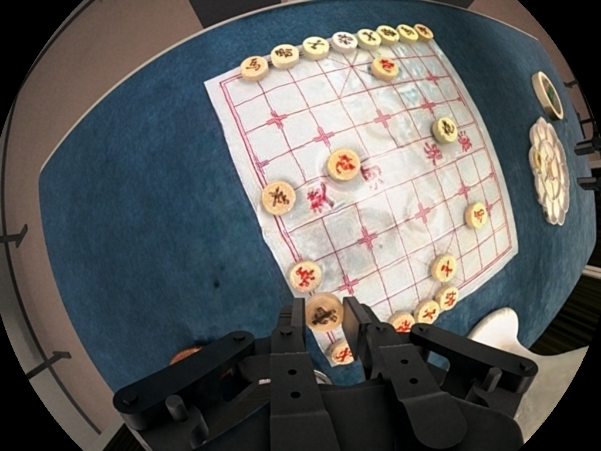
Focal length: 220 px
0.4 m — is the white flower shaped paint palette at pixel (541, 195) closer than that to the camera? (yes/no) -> Yes
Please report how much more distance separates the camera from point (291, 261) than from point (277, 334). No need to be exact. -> The gap is 0.09 m.
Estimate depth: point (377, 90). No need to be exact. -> It's 0.16 m away.
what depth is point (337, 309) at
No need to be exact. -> Close to 0.12 m.
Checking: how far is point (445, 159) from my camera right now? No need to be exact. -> Estimated at 0.16 m.
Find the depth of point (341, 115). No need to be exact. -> The depth is 0.16 m.
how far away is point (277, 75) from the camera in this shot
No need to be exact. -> It's 0.16 m away.
